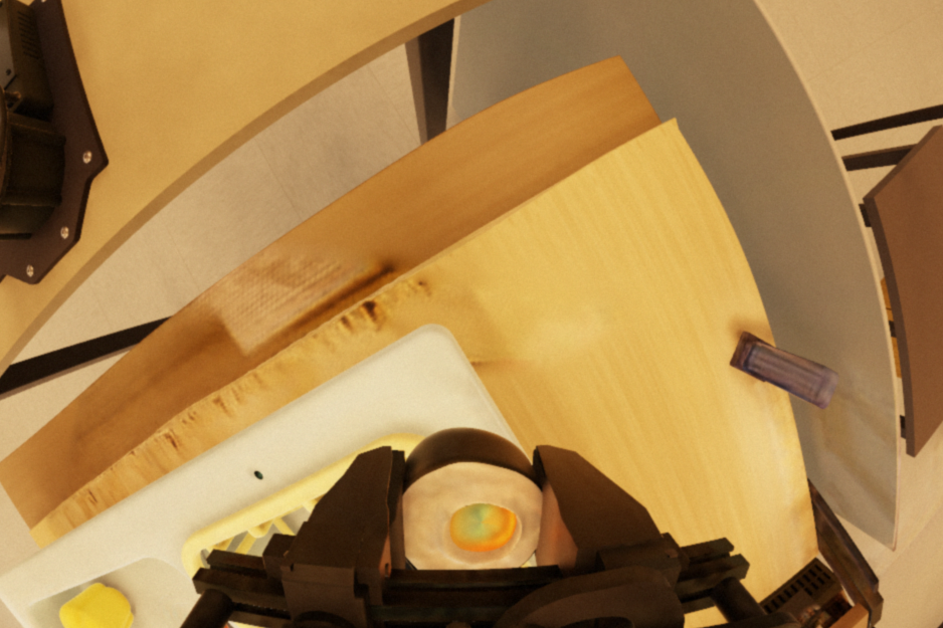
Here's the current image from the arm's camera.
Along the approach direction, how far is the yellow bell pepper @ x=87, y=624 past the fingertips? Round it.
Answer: Approx. 2 inches.
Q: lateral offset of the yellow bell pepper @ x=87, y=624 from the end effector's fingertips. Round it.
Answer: Left 9 inches.
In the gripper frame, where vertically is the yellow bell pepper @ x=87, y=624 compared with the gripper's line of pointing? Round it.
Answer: Down 7 inches.
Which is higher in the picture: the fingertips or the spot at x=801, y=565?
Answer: The fingertips.
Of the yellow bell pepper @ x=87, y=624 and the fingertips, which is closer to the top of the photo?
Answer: The fingertips.
